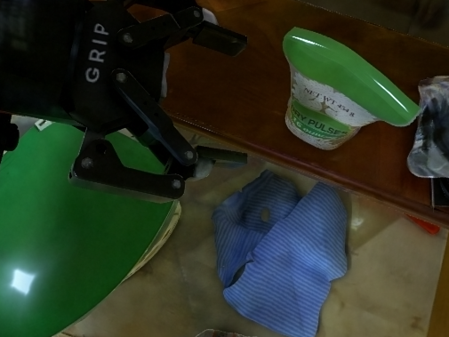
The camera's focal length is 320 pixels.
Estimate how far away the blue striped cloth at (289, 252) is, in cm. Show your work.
Physical size ≈ 24.3 cm
Edge pixels: (212, 214), (340, 277)
Size in pixels = √((340 - 212)² + (277 - 214)²) = 143 px
Depth = focal length × physical size / size in pixels = 320 × 24.3 / 143 = 54.4 cm
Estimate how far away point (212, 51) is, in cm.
52.1
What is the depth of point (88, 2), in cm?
19.1
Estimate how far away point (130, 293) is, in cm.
56.2
